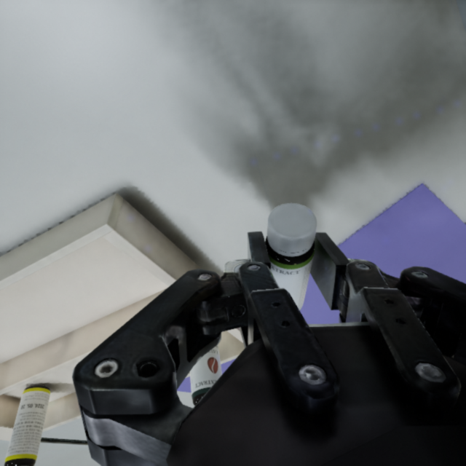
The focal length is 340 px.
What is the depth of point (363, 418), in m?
0.070
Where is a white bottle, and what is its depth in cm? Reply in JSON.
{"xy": [20, 440], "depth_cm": 28.5}
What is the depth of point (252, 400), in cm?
7.4
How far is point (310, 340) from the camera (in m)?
0.081
